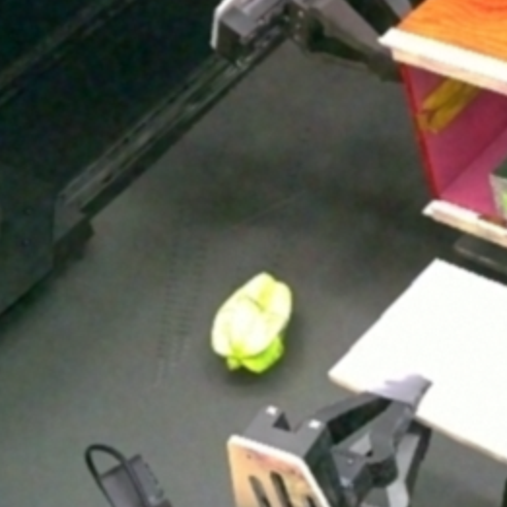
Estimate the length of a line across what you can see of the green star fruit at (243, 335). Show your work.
True span: about 4.8 cm
Edges: (215, 320), (279, 355)
Span in pixels = sqrt((279 - 215)^2 + (355 - 320)^2) = 73 px
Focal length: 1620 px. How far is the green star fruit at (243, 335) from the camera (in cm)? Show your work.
Distance = focal length * true span / span in pixels = 1620 * 4.8 / 73 = 106.5 cm
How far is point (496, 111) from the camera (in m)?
1.089
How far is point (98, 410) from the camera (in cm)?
108.5
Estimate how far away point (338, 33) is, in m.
1.027
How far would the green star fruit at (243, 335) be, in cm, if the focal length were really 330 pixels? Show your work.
Distance = focal length * true span / span in pixels = 330 * 4.8 / 73 = 21.7 cm
